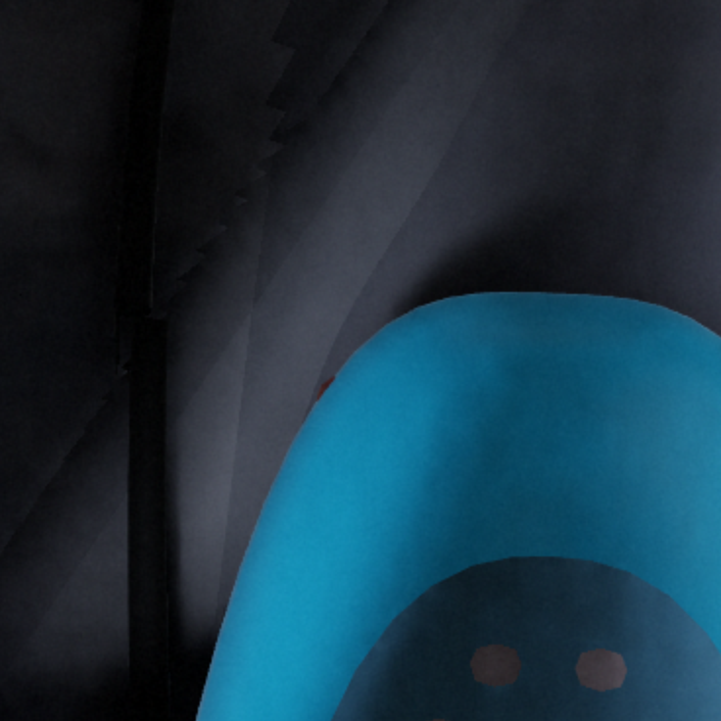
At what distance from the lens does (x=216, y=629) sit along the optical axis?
149 mm

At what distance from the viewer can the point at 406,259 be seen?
6.03 inches

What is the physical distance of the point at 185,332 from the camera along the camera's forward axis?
0.156m

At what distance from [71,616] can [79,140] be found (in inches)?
2.06

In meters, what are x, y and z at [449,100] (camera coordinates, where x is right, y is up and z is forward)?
(0.010, 0.029, 0.157)

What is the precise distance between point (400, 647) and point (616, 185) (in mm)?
69

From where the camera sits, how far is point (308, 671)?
0.306 feet

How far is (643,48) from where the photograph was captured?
15.0 centimetres

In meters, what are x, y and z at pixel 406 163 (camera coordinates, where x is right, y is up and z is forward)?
(0.005, 0.022, 0.156)

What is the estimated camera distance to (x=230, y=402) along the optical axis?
0.153m

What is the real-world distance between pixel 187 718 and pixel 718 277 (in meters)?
0.069

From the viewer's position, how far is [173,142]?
160mm

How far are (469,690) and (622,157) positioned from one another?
0.239ft

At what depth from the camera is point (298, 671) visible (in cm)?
9.3

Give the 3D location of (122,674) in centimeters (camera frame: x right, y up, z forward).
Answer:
(-2.4, -3.2, 14.9)

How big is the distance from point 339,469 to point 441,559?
0.010 meters

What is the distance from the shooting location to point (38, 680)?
150 mm
